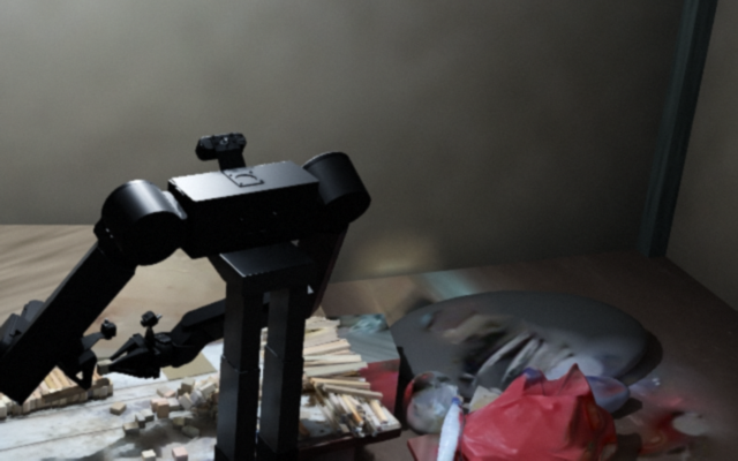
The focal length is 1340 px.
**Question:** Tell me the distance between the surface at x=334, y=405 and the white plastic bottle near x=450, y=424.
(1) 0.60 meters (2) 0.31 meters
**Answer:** (1)

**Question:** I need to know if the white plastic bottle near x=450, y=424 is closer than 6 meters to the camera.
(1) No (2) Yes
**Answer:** (2)

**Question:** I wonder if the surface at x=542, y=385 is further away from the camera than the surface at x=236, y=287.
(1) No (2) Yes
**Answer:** (2)

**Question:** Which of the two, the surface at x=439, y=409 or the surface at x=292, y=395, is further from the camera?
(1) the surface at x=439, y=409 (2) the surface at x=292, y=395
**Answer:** (1)

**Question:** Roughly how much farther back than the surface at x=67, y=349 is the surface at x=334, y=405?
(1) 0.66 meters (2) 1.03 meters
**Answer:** (1)

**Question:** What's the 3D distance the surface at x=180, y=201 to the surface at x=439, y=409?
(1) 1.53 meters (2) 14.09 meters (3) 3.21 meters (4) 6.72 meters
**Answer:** (1)

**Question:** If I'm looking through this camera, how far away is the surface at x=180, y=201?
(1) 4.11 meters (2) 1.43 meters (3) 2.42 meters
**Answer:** (3)

